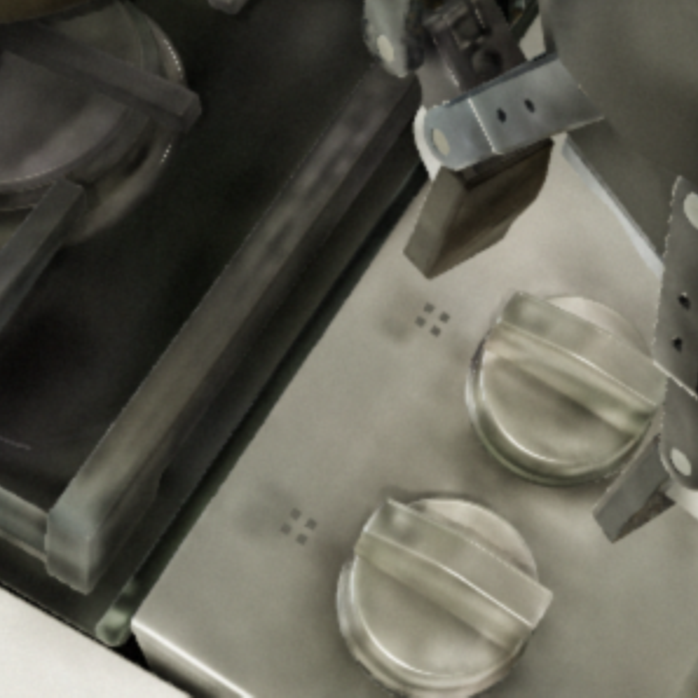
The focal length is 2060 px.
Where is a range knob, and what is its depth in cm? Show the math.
Position in the image: (453, 558)
Endpoints: (393, 690), (484, 507)
Size in pixels = √((484 - 393)² + (690 - 507)²) = 204 px
Physical size ≈ 5.3 cm
Depth = focal length × physical size / size in pixels = 2060 × 5.3 / 204 = 53.5 cm
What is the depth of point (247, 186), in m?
0.649
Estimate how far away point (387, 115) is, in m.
0.591
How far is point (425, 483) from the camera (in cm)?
56.2
